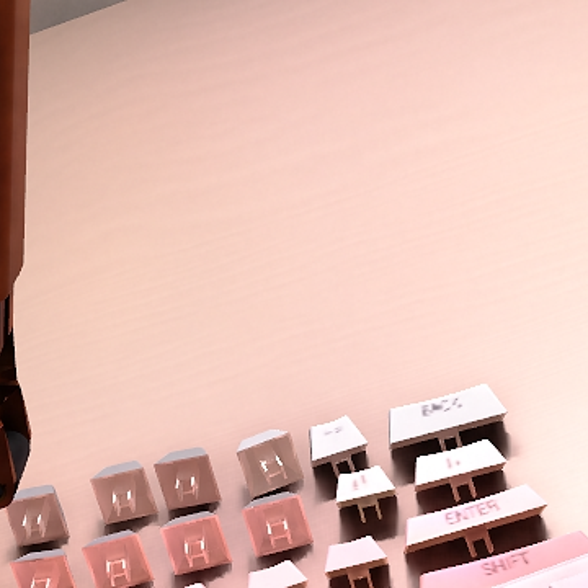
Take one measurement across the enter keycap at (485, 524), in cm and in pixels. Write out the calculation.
True size: about 4.3 cm
Edge pixels: (403, 549), (545, 507)
Apparent size = sqrt((545 - 403)^2 + (549 - 507)^2) = 148 px
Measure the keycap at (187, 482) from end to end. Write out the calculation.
True size: about 1.9 cm
Edge pixels: (178, 451), (194, 504)
Apparent size = sqrt((194 - 178)^2 + (504 - 451)^2) = 55 px
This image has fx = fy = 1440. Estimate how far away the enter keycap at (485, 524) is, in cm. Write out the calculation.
Depth = focal length * true size / apparent size = 1440 * 4.3 / 148 = 41.8 cm
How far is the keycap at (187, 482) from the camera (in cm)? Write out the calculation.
Depth = focal length * true size / apparent size = 1440 * 1.9 / 55 = 49.7 cm
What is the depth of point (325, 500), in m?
0.463
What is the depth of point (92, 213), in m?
0.667
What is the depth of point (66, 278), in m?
0.626
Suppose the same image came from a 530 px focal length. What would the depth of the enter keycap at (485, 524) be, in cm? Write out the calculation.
Depth = focal length * true size / apparent size = 530 * 4.3 / 148 = 15.4 cm
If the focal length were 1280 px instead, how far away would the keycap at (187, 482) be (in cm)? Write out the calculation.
Depth = focal length * true size / apparent size = 1280 * 1.9 / 55 = 44.2 cm
